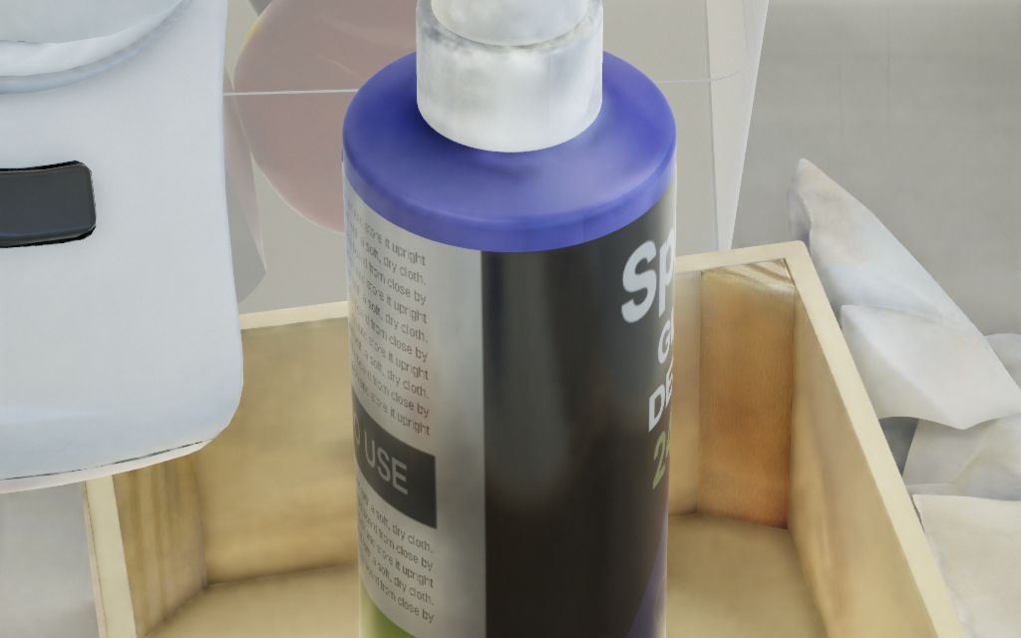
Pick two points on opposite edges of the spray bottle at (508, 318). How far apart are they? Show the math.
True size ≈ 4.9 cm
Edge pixels: (348, 318), (674, 318)
Size in pixels = 674 - 348 = 326 px
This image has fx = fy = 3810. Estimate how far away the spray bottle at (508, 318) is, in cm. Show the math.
Distance from the camera = focal length * true size / size in pixels = 3810 * 4.9 / 326 = 57.3 cm
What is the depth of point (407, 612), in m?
0.599
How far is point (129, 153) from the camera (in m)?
0.486
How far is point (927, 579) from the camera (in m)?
0.603
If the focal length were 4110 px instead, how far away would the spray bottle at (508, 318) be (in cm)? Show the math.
Distance from the camera = focal length * true size / size in pixels = 4110 * 4.9 / 326 = 61.8 cm
